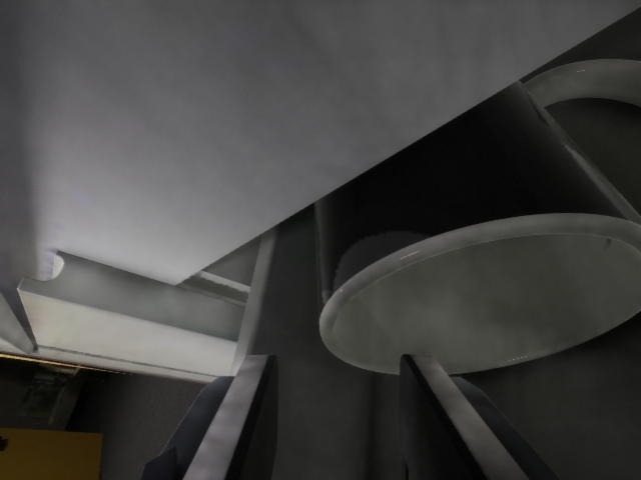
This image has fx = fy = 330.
> The cupboard door at (113, 320) — how far ahead of the fingertips along the approach axis?
(A) 11.8cm
(B) 7.6cm
(B) 7.6cm
> Homework: in the wrist camera image, how far above or below the gripper axis is the point at (101, 194)?
(A) up 4.5cm
(B) down 4.5cm
(A) up 4.5cm
> Figure out the distance from the fingertips to the point at (553, 137).
(A) 13.4cm
(B) 7.4cm
(C) 4.1cm
(B) 7.4cm
> Does the ray from the fingers go within 4cm of the cupboard door at (113, 320)?
(A) Yes
(B) No
(B) No
> Is the point at (217, 315) positioned less than 5cm from the arm's fingertips?
(A) No
(B) Yes
(A) No
